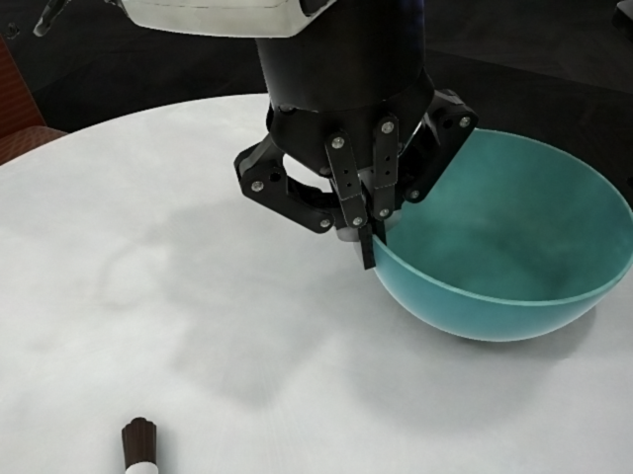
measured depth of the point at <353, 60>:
22.6 centimeters.
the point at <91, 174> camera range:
51.3 centimeters.
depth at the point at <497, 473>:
30.5 centimeters.
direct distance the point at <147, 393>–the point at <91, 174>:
24.7 centimeters.
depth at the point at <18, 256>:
43.6 centimeters.
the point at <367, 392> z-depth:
34.2 centimeters.
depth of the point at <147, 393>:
34.5 centimeters.
